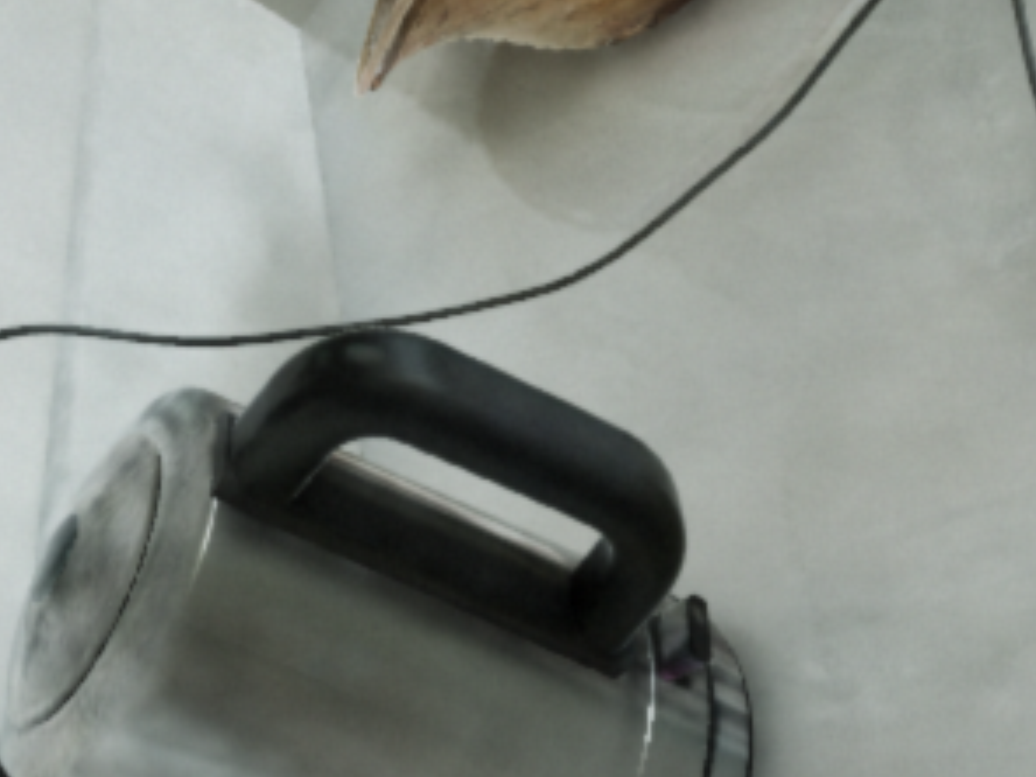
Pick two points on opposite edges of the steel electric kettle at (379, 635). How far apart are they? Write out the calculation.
Actual size ≈ 19.3 cm
Edges: (70, 503), (710, 776)
Size in the image = sqrt((710 - 70)^2 + (776 - 503)^2) = 696 px
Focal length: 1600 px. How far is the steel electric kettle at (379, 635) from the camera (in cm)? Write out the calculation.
Distance = focal length * actual size / size in the image = 1600 * 19.3 / 696 = 44.4 cm
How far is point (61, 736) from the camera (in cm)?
40.4
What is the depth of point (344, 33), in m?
1.068
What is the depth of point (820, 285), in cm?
53.4
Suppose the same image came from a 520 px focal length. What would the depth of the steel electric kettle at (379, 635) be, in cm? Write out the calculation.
Distance = focal length * actual size / size in the image = 520 * 19.3 / 696 = 14.4 cm
